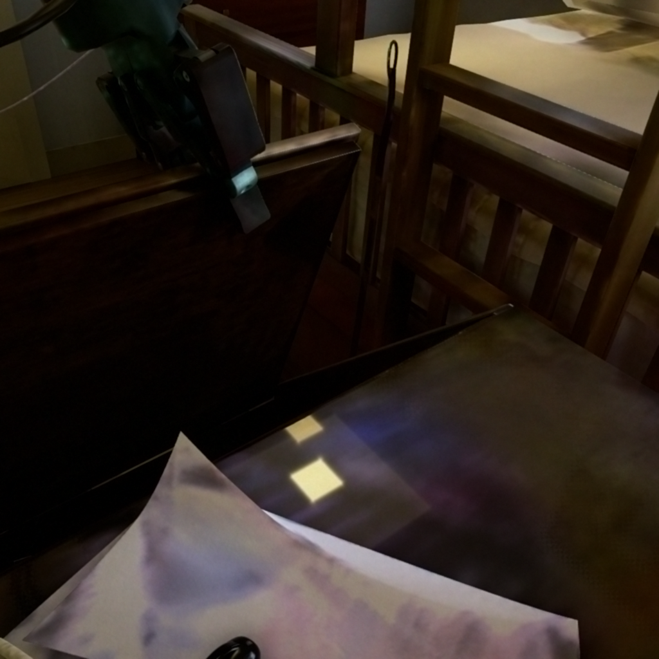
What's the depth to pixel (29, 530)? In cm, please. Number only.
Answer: 54.9
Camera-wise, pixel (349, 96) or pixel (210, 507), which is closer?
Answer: pixel (210, 507)
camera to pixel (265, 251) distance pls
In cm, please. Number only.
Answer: 45.6
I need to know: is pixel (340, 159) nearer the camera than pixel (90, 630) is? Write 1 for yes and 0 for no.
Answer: 0
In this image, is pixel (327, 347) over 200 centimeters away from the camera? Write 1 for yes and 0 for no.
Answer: 0
